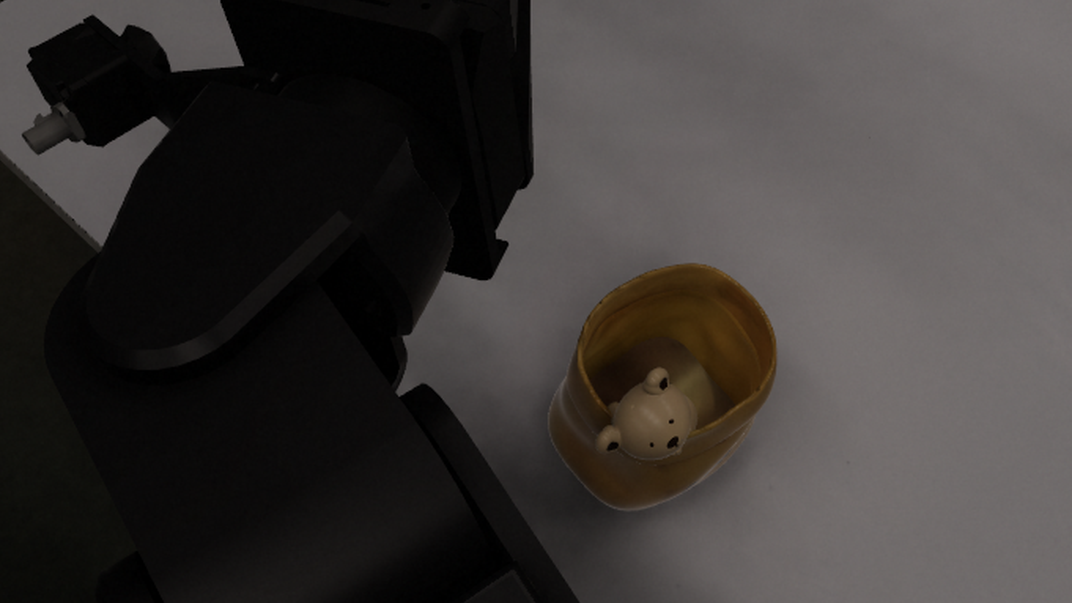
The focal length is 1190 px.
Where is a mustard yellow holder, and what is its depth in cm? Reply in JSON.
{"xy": [704, 353], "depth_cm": 51.3}
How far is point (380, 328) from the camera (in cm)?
31.0
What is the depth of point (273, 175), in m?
0.281
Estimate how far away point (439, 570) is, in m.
0.244
